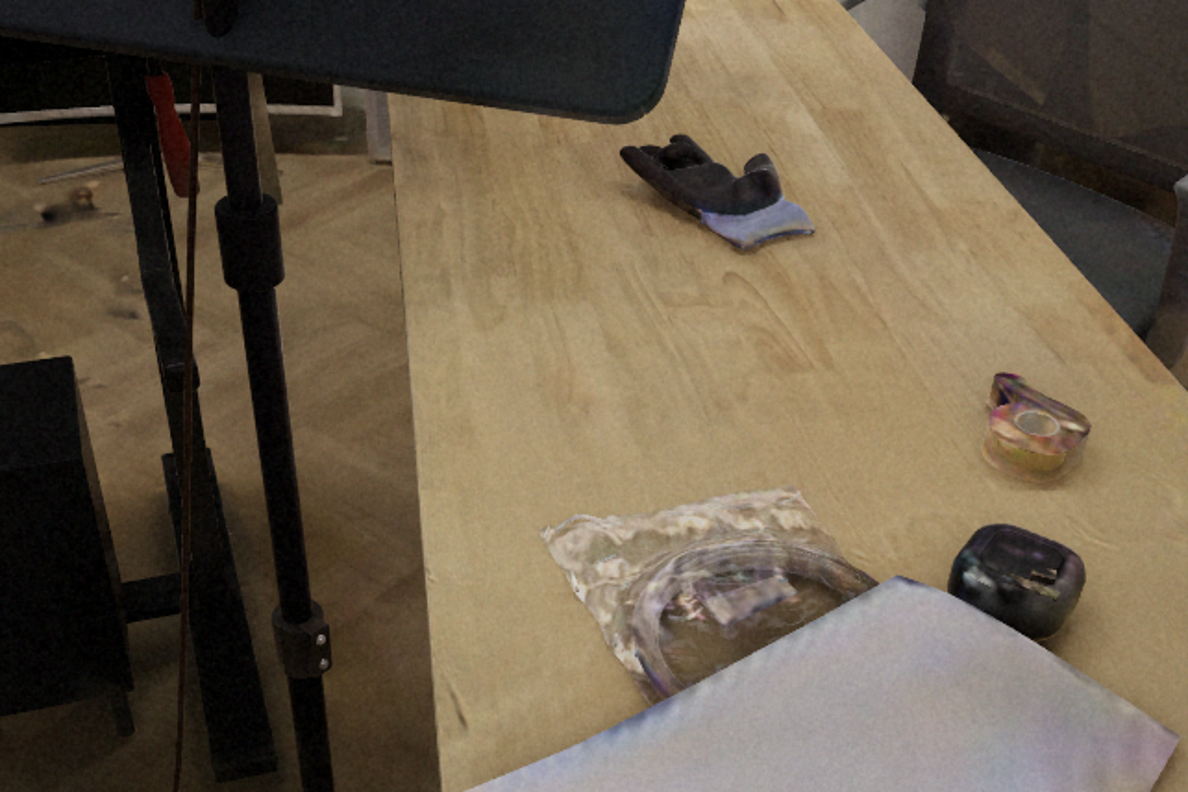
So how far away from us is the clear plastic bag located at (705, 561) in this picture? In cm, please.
That's 73.6 cm.
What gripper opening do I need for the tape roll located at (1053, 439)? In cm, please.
My estimate is 5.8 cm.
